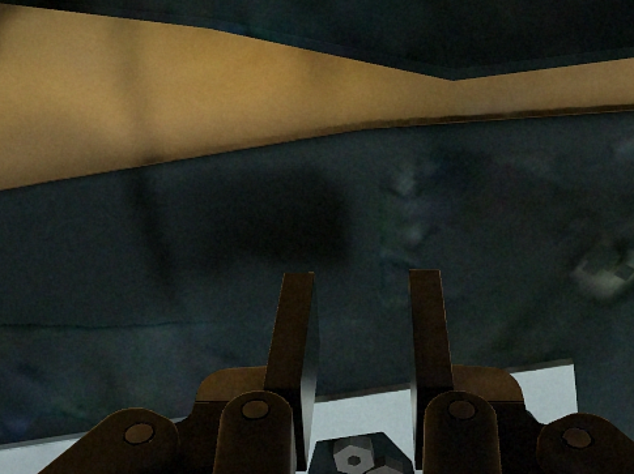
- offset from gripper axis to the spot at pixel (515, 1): right 1.5 inches, up 2.2 inches
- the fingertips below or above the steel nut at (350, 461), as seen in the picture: above
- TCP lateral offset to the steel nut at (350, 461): left 0.2 inches
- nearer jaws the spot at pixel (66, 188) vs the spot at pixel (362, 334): the spot at pixel (362, 334)
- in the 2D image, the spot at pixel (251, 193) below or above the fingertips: above
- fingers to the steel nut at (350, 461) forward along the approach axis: 2.1 inches
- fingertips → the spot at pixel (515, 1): 3.3 inches
